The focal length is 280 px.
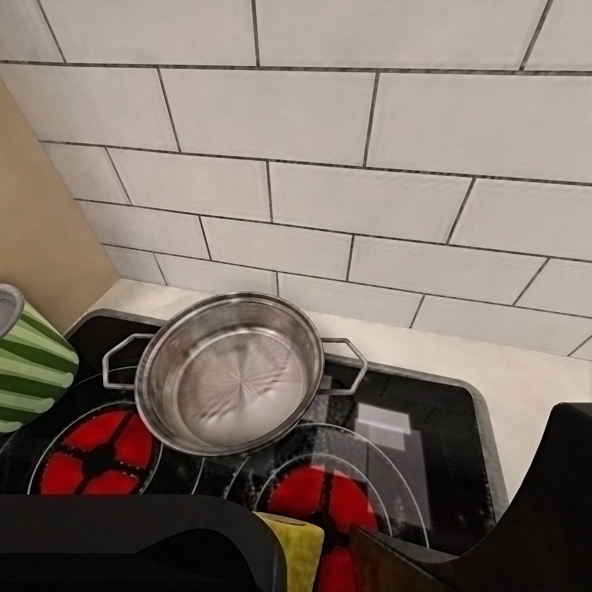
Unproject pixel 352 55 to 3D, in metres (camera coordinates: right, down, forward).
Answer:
(0.022, -0.093, 0.109)

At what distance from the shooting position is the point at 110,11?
0.119 metres

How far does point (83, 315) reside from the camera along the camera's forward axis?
8.62 inches

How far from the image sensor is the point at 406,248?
0.161 m

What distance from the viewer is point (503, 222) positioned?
0.138 meters

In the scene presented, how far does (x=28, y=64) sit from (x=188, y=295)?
0.506ft

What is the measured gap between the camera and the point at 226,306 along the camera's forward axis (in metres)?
0.186

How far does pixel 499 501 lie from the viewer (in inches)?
5.08

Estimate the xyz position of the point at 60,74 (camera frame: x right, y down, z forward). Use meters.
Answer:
(-0.118, -0.111, 0.141)

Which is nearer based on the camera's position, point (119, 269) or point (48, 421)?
point (48, 421)

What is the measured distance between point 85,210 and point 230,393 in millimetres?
168

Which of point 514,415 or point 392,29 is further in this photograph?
point 514,415

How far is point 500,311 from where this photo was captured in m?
0.175

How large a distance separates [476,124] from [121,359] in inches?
9.05

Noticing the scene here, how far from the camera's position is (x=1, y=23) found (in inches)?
5.19

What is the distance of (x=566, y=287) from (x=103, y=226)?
0.300 m

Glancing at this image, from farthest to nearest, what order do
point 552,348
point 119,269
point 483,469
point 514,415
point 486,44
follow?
point 119,269 > point 552,348 > point 514,415 > point 483,469 > point 486,44

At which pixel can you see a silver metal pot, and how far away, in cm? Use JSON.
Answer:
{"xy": [229, 369], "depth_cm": 17.8}
